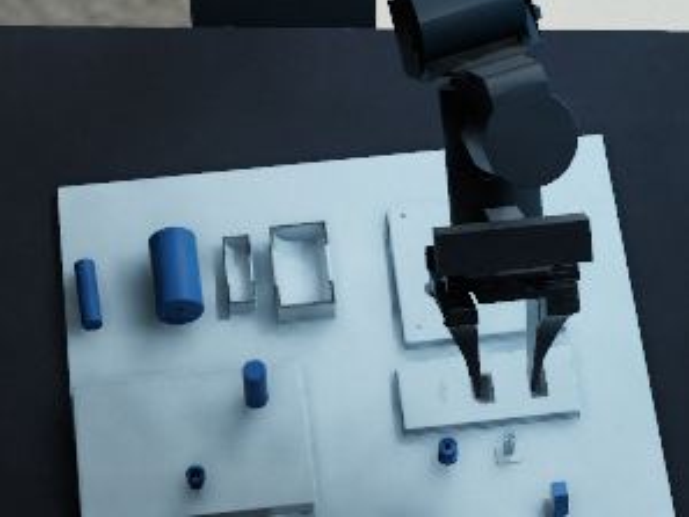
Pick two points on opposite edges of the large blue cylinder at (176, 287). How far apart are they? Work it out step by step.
Physical size ≈ 6.6 cm
Opposite edges: (170, 227), (181, 324)
Size in the image = √((181 - 170)² + (324 - 227)²) = 98 px
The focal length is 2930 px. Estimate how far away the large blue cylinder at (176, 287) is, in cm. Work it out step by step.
Depth = focal length × physical size / size in the image = 2930 × 6.6 / 98 = 197.3 cm
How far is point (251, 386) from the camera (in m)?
1.906
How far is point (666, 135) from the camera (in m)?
2.091
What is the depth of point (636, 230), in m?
2.044
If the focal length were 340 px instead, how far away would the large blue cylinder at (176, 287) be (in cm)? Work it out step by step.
Depth = focal length × physical size / size in the image = 340 × 6.6 / 98 = 22.9 cm
